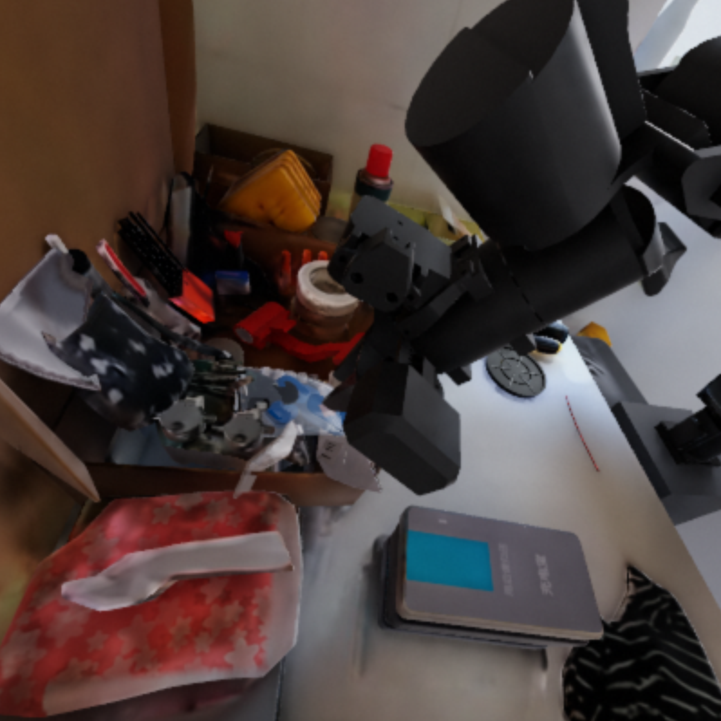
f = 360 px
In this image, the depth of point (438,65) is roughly 13.0 centimeters.
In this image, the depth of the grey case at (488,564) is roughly 23.7 centimeters.
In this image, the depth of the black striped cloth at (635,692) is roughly 26.0 centimeters.
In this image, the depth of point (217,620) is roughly 20.2 centimeters.
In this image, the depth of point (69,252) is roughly 23.2 centimeters.
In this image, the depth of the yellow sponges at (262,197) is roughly 43.5 centimeters.
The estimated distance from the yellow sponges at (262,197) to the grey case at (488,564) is 43.1 centimeters.
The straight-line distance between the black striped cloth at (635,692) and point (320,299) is 44.4 centimeters.
